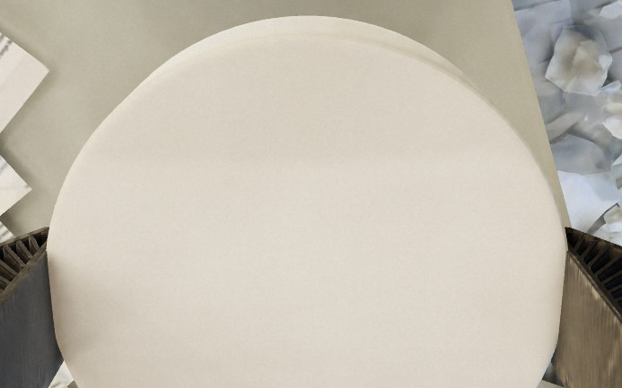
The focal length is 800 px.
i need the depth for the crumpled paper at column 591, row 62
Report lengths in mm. 968 millimeters
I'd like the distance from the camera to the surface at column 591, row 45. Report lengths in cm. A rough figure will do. 96 centimeters
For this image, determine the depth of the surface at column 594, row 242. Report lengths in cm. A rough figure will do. 15 centimeters
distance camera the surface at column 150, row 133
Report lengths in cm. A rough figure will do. 14 centimeters
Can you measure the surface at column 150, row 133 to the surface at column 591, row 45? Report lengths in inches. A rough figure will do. 36 inches
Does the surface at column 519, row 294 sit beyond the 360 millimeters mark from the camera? no
